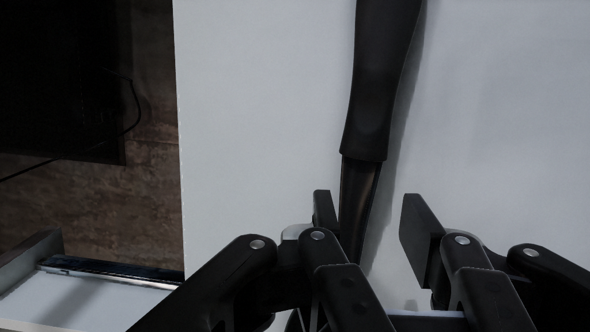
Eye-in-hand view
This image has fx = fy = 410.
Input: The spot at (277, 140) is to the right of the end effector, true? Write 1 for yes and 0 for no.
Output: 0
Input: would 31 mm of forward travel leave the gripper short of the spot at (277, 140)
Write 1 for yes and 0 for no.
Output: 1
Input: Estimate the distance from the fingertips to the spot at (462, 85). I need it in millimeters.
Output: Around 91 mm to the spot at (462, 85).
